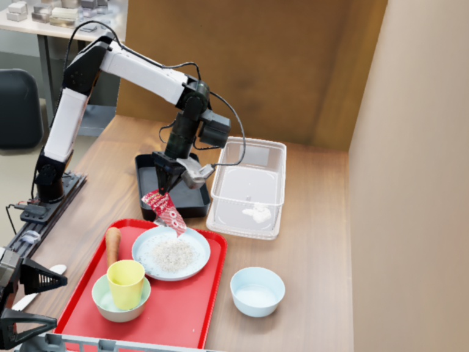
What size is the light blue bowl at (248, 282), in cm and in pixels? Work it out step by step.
True size ≈ 12.1 cm
Edge pixels: (233, 275), (277, 305)
Apparent size = √((277 - 233)² + (305 - 275)²) = 53 px
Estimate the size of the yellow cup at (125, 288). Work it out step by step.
True size ≈ 10.3 cm
Edge pixels: (125, 259), (125, 309)
Apparent size = 309 - 259 = 50 px
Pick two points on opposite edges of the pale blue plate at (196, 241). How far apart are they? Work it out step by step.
True size ≈ 18.5 cm
Edge pixels: (132, 252), (209, 255)
Apparent size = √((209 - 132)² + (255 - 252)²) = 77 px
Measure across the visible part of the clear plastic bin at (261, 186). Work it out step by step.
True size ≈ 18.6 cm
Edge pixels: (213, 179), (284, 188)
Apparent size = √((284 - 213)² + (188 - 179)²) = 72 px
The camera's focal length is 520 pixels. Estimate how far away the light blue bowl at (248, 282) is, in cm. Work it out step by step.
Distance from the camera = focal length × true size / apparent size = 520 × 12.1 / 53 = 118.7 cm
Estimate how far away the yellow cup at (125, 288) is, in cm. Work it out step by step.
Distance from the camera = focal length × true size / apparent size = 520 × 10.3 / 50 = 107.1 cm
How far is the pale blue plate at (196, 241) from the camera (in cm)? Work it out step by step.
Distance from the camera = focal length × true size / apparent size = 520 × 18.5 / 77 = 124.9 cm
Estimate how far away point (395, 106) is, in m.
1.100
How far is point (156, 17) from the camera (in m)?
1.613
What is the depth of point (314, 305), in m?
1.158
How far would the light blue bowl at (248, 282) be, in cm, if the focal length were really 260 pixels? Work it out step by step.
Distance from the camera = focal length × true size / apparent size = 260 × 12.1 / 53 = 59.4 cm
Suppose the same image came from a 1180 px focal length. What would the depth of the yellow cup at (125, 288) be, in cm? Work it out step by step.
Distance from the camera = focal length × true size / apparent size = 1180 × 10.3 / 50 = 243.1 cm
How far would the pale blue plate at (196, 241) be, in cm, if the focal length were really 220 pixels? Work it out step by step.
Distance from the camera = focal length × true size / apparent size = 220 × 18.5 / 77 = 52.9 cm
